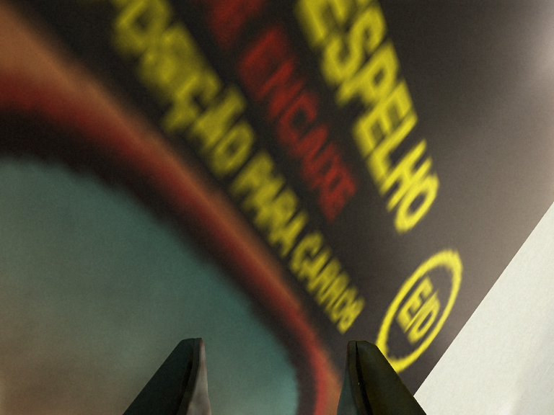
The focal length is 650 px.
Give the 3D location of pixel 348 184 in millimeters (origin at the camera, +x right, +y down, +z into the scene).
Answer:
(14, -5, 131)

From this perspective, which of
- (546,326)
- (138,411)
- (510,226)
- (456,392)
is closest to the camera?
(138,411)

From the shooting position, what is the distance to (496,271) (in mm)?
210

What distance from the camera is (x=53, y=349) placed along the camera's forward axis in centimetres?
9.5

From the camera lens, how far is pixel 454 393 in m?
0.289

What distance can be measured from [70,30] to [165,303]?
4.8cm

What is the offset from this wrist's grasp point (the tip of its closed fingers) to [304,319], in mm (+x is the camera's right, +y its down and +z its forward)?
(7, -2, 40)

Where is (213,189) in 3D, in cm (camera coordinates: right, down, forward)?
(-1.0, -0.3, 10.5)

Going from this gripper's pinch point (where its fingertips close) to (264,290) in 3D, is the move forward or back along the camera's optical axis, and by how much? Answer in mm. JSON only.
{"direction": "forward", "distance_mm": 26}

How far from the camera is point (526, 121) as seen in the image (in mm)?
179

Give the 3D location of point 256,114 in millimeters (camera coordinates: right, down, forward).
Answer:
(-3, -15, 105)

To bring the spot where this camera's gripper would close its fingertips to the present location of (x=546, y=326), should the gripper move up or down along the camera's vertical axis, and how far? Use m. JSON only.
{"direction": "down", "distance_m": 0.038}

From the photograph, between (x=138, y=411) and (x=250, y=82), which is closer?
(x=138, y=411)

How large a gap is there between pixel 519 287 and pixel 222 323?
20.7 cm

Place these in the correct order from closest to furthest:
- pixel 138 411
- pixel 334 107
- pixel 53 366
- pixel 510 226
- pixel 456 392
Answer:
pixel 138 411 → pixel 53 366 → pixel 334 107 → pixel 510 226 → pixel 456 392

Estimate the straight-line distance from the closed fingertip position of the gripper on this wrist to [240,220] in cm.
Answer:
2.7

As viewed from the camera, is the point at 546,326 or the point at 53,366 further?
the point at 546,326

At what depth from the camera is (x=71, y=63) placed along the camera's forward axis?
0.259ft

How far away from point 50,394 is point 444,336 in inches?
5.30

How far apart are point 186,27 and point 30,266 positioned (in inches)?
1.51

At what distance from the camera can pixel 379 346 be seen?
171mm

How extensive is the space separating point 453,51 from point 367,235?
0.043m

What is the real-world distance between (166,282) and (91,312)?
0.013m

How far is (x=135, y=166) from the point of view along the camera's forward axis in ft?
0.302

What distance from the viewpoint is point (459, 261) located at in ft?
0.609

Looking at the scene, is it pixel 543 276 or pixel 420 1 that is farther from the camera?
pixel 543 276

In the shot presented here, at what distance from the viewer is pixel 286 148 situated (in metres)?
0.113
